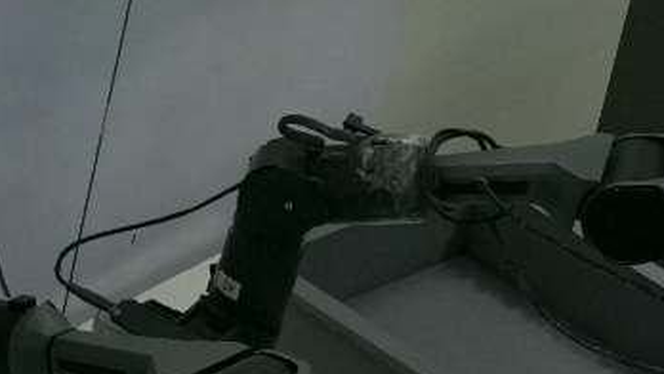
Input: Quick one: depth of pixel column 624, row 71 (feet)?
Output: Approximately 18.0 ft.
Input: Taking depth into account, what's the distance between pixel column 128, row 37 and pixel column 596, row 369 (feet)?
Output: Approximately 1.5 ft.
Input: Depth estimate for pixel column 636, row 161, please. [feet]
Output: Approximately 13.4 ft.
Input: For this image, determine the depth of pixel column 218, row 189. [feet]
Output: Approximately 14.9 ft.
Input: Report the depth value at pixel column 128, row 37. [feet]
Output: Approximately 14.1 ft.
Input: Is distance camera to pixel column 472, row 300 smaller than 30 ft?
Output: Yes.
